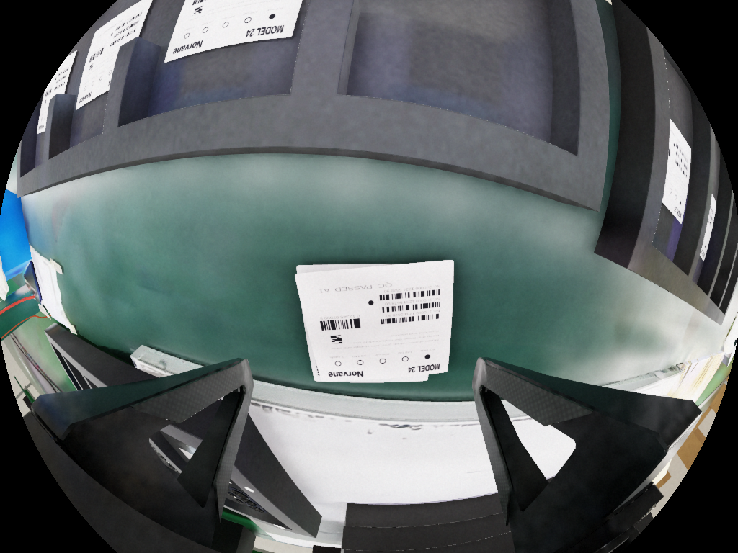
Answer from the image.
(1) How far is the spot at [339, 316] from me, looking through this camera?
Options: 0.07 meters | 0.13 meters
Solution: 0.13 meters
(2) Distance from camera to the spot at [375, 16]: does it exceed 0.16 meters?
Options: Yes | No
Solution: No
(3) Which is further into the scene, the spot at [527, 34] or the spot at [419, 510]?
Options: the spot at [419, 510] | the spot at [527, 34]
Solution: the spot at [419, 510]
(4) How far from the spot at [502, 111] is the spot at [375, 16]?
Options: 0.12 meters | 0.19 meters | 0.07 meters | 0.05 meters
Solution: 0.07 meters
